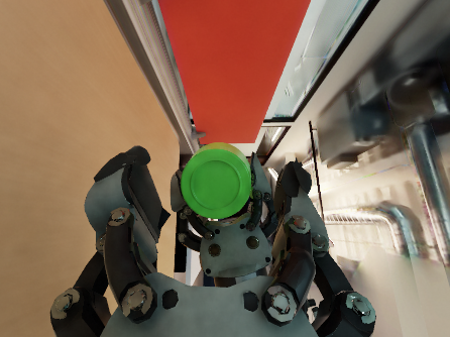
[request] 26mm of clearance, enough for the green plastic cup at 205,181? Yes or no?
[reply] No.
